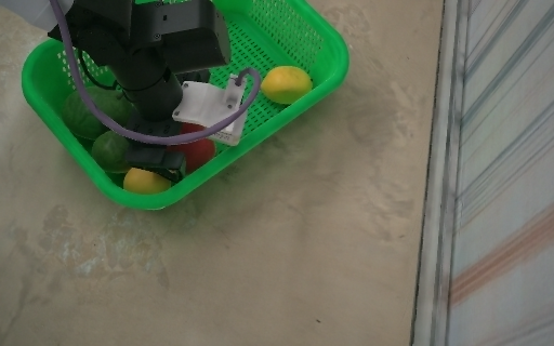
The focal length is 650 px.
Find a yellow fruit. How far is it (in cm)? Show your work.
Location: (286, 89)
Opposite edges: (271, 100), (301, 69)
Size in the image = √((301 - 271)² + (100 - 69)²) = 43 px
True size ≈ 5.9 cm
Depth = focal length · true size / size in the image = 650 · 5.9 / 43 = 89.2 cm
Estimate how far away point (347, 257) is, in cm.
83.5
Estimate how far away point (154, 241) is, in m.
0.808
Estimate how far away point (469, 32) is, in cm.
105.7
